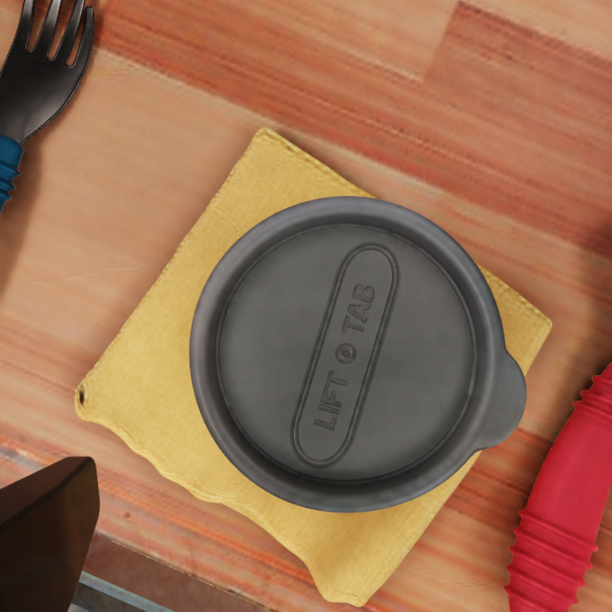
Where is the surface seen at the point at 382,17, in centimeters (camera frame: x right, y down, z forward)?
(2.5, -9.4, 21.6)

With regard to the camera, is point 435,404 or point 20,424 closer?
point 435,404

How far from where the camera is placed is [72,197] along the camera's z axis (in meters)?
0.212

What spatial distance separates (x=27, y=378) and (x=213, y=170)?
88 millimetres

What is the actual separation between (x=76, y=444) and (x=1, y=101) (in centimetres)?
11.1

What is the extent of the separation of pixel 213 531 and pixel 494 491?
87 mm

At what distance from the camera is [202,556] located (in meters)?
0.202

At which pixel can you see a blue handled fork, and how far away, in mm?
(33, 94), 212 mm

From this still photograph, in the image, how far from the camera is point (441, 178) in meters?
0.211

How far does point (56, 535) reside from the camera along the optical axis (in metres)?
0.091

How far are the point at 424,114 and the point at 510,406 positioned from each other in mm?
112

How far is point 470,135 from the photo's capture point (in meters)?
0.212

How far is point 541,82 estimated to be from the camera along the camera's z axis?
213mm

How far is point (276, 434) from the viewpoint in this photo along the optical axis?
5.64 inches

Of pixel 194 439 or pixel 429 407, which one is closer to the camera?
pixel 429 407

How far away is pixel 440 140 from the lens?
0.212m

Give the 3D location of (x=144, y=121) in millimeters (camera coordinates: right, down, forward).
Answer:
(-52, -60, 214)

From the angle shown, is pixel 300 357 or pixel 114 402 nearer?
pixel 300 357
